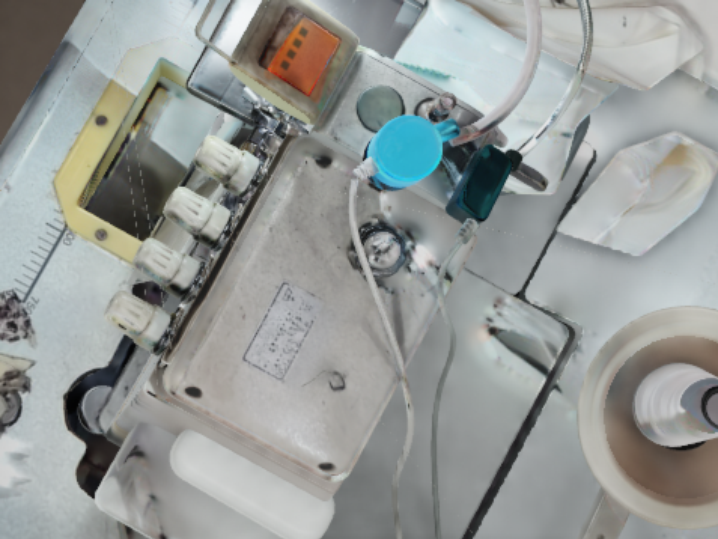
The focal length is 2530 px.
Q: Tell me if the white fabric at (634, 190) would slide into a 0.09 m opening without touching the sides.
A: Yes
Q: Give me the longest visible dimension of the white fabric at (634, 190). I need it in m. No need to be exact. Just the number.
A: 0.1
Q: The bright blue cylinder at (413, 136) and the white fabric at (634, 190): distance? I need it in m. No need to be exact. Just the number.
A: 0.3
